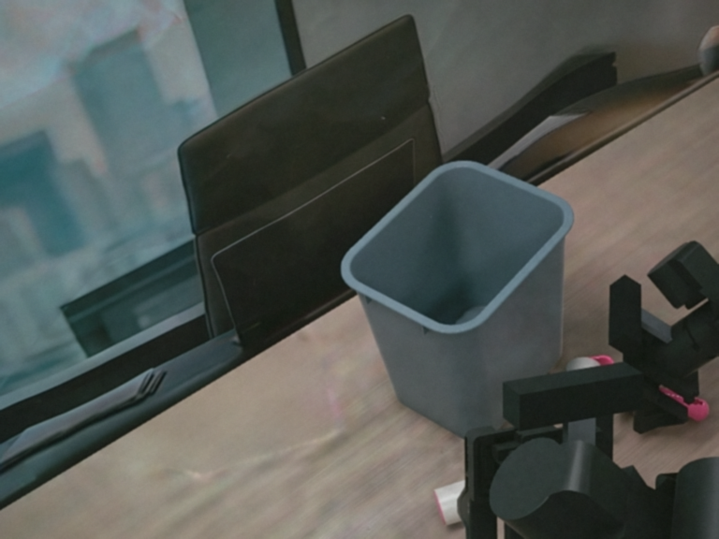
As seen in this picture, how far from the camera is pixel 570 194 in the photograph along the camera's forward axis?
175.7 centimetres

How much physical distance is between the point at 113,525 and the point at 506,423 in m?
0.502

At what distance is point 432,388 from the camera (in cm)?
144.0

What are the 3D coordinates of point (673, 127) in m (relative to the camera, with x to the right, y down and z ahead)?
(0.472, -0.213, 1.816)

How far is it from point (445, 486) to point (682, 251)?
15.73 inches

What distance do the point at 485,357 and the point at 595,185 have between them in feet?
1.624

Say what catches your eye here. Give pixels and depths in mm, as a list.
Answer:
- grey trash bin [467,257]: 1574 mm

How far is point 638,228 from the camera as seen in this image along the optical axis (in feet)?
5.530

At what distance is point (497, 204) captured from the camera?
1.481 meters

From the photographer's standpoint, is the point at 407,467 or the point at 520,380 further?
the point at 407,467

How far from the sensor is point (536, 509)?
70.0cm

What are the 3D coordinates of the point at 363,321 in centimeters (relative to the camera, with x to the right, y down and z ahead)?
(0.6, 7.1, 165.5)

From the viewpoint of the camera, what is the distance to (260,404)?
1.586 metres

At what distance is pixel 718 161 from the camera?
1.750 metres

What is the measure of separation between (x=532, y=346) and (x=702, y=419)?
0.722 ft

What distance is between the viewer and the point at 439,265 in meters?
1.543

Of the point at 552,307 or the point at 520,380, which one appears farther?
the point at 552,307

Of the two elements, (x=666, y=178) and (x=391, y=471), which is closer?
(x=391, y=471)
